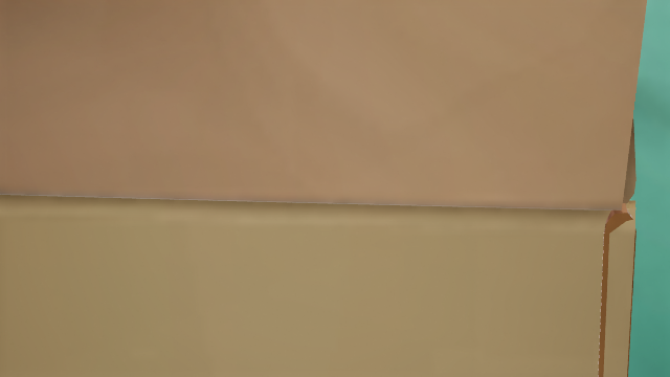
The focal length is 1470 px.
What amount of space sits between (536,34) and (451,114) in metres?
0.022

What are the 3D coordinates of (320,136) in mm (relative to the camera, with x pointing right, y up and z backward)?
(-2, 9, -246)

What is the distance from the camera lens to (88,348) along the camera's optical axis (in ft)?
0.949

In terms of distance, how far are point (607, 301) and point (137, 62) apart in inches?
3.70

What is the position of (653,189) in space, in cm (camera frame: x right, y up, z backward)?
(33.3, -0.1, -153.6)

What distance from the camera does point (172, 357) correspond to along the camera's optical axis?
28.8cm

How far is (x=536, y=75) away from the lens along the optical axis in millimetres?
231

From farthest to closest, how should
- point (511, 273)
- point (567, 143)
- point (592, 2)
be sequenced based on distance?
point (511, 273) > point (567, 143) > point (592, 2)

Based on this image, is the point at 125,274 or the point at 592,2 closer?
the point at 592,2

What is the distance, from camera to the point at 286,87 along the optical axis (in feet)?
0.781

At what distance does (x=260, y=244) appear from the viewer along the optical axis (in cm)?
26.7

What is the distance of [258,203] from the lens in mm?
263

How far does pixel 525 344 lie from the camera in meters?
0.273

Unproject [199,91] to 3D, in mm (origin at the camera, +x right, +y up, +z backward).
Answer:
(-22, 16, -241)

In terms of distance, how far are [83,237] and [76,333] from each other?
0.025 metres

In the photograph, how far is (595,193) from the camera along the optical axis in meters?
0.249

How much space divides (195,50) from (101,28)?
0.60 inches

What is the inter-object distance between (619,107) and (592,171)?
0.049ft

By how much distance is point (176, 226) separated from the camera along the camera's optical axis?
0.876 feet

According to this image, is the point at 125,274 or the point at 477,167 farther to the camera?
the point at 125,274

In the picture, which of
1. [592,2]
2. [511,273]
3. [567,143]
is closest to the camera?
[592,2]

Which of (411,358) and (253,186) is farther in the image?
(411,358)
